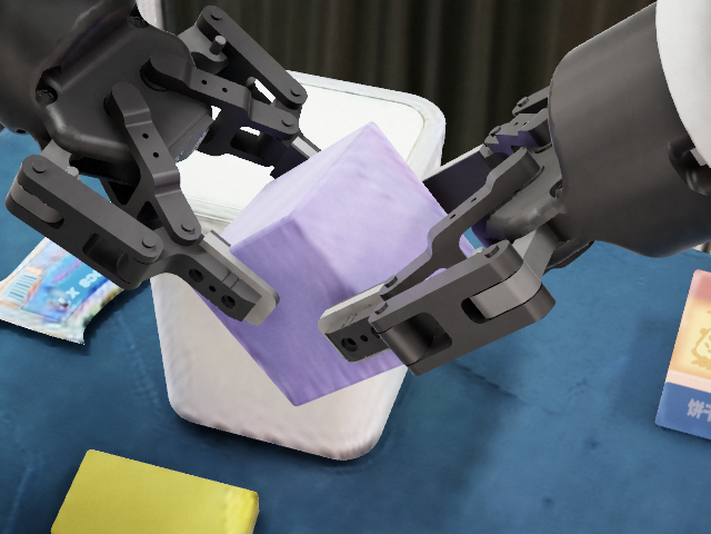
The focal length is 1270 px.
**Question:** Given 100 cm, is the point at x=322, y=492 nearer the camera than that? Write 1 for yes and 0 for no.
**Answer:** 1

**Question:** how much further back is the point at x=123, y=527 compared to the point at x=183, y=130
**Answer:** ~16.0 cm

**Question:** More than 90 cm between the camera and the point at x=9, y=6? Write 1 for yes and 0 for no.
**Answer:** 0

**Question:** Is distance camera to the point at x=544, y=485 smaller than 200 cm? Write 1 for yes and 0 for no.
**Answer:** 1

**Question:** Along the viewing direction, how far away is the point at x=303, y=79?
**Answer:** ~71.6 cm

**Question:** Along the viewing direction, how far away is the point at x=543, y=395?
**Answer:** ~76.7 cm

**Question:** What's the straight distance from the point at x=183, y=130 over to the point at x=322, y=492?
**Answer:** ~27.4 cm

